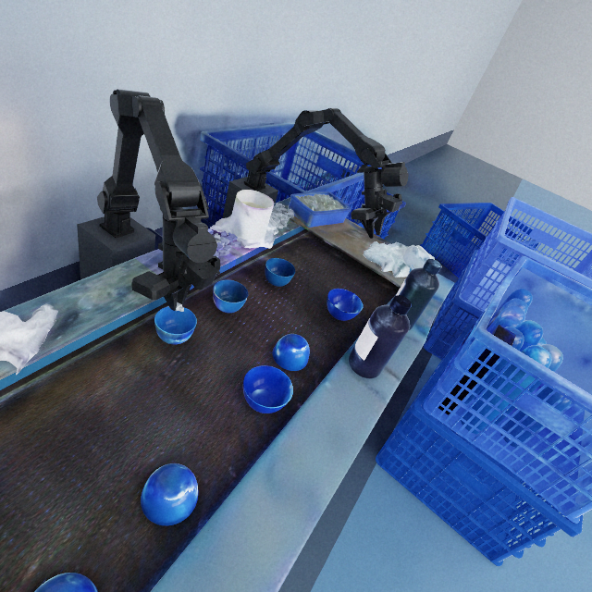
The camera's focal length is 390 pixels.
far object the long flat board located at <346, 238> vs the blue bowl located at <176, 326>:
long flat board
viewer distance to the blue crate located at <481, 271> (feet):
6.6
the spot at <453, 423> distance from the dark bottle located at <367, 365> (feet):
2.3
